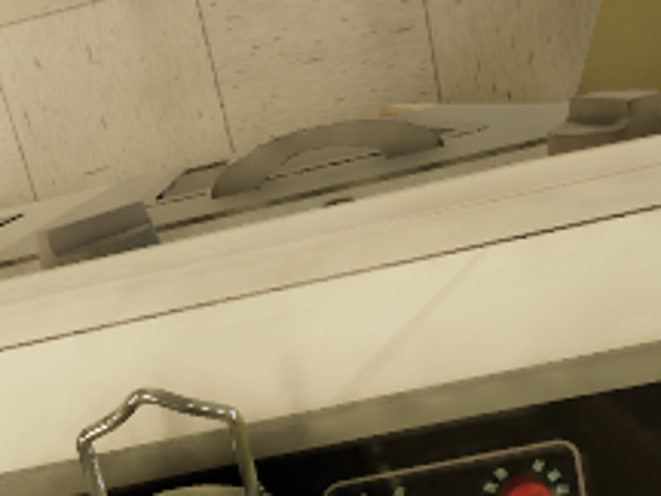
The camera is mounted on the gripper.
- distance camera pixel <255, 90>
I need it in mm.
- 773 millimetres
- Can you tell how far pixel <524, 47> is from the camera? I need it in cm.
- 81.7 centimetres
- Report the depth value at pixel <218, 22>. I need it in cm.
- 74.2 centimetres
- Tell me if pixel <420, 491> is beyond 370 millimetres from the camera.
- nope
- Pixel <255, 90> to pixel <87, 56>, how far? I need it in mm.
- 244 millimetres
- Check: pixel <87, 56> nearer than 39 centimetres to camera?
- nope
